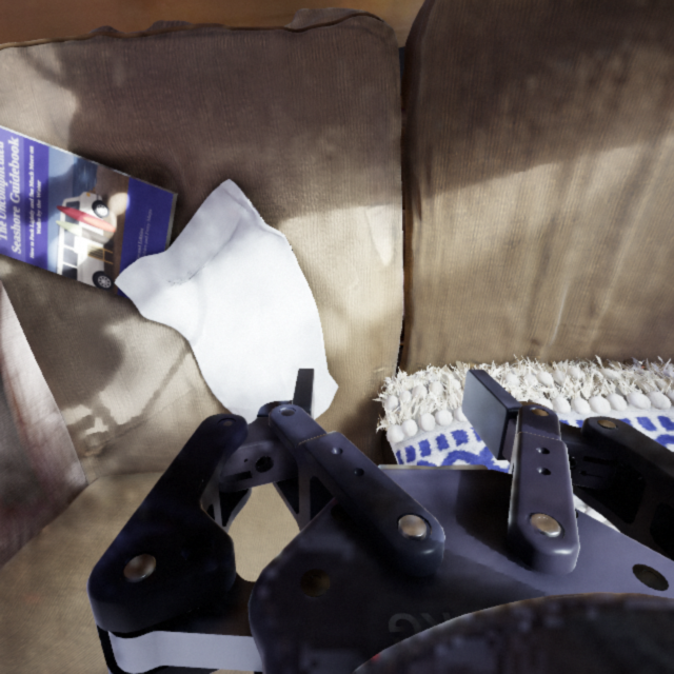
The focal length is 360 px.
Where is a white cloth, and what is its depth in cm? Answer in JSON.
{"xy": [211, 297], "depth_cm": 47.1}
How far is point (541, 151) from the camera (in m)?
0.374
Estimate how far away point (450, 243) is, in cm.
43.8
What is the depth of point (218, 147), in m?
0.396
